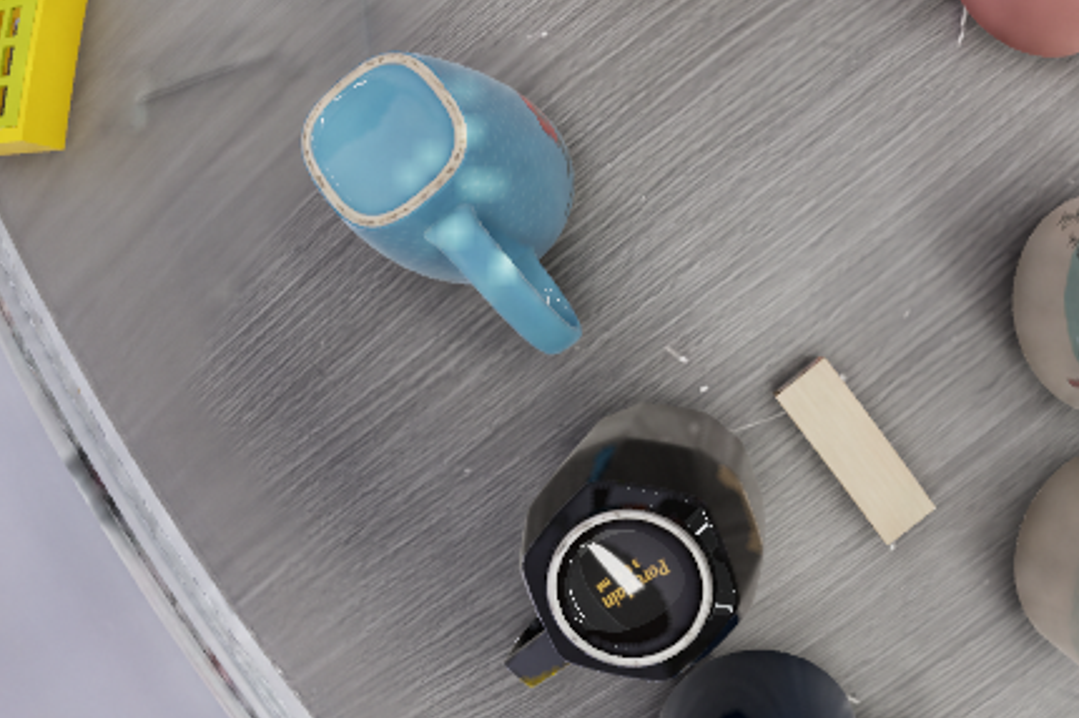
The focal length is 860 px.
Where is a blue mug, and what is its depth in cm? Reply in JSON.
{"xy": [480, 217], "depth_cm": 27.0}
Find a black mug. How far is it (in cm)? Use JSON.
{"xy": [661, 568], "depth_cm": 24.0}
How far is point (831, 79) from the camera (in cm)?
31.7
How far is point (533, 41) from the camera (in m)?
0.337
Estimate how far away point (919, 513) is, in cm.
31.4
